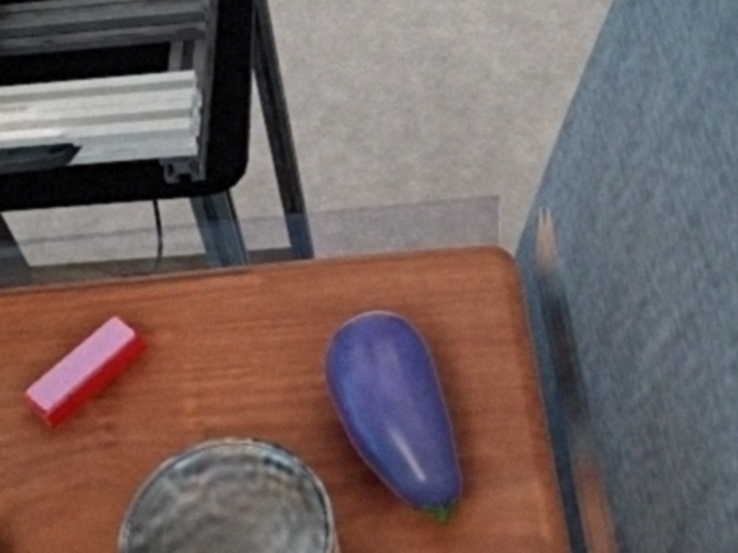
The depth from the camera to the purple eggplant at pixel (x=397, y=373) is 37.3 cm.
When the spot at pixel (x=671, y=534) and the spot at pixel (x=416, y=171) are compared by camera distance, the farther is the spot at pixel (x=416, y=171).
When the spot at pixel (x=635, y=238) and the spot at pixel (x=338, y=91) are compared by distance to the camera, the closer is the spot at pixel (x=635, y=238).
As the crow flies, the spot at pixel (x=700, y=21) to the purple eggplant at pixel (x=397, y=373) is 15.4 cm.
